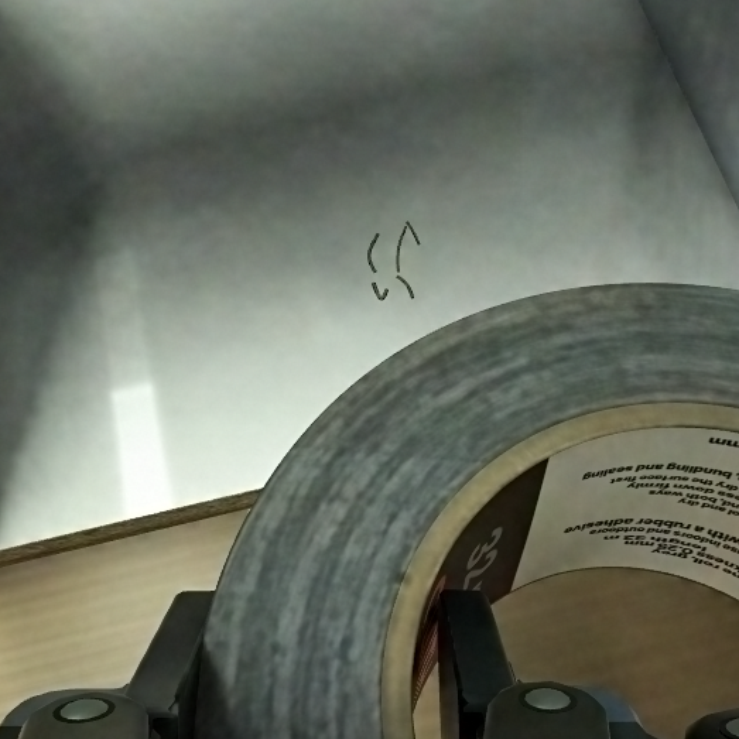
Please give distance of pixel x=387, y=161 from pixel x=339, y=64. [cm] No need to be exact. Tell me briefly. It comes to 5 centimeters.
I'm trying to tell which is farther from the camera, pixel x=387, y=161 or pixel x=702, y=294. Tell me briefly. It would be pixel x=387, y=161.
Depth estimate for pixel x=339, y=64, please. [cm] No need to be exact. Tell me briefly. 44 centimeters, roughly.
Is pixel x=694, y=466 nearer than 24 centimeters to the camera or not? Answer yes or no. Yes
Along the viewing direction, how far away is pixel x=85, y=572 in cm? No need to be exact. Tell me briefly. About 36 centimeters from the camera.
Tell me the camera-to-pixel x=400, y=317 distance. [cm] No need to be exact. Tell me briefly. Looks like 38 centimeters.
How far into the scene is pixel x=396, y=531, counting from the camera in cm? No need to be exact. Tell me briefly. Its depth is about 14 centimeters.
